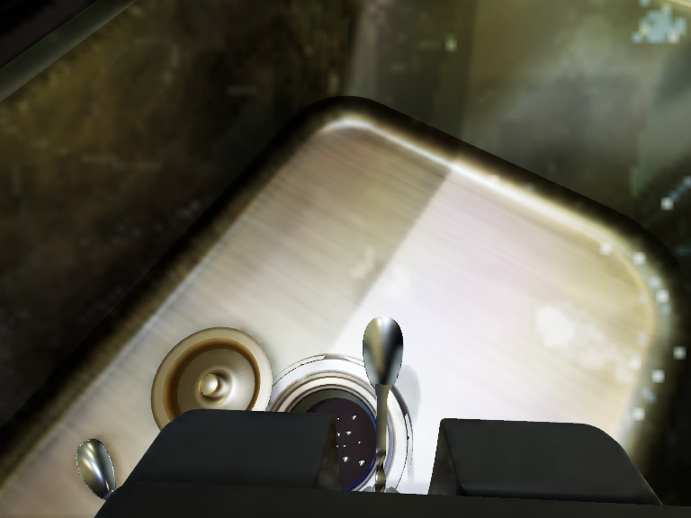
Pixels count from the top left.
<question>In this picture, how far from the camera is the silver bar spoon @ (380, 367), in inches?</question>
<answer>Maybe 7.4 in.</answer>
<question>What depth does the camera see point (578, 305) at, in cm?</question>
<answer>Point (578, 305) sits about 30.0 cm away.</answer>
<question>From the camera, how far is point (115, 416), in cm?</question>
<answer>It's roughly 29.2 cm from the lens.</answer>
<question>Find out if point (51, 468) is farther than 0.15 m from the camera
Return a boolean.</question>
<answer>true</answer>
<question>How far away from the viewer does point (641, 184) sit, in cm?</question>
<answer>Close to 27.6 cm.</answer>
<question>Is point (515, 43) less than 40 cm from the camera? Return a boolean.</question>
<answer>true</answer>
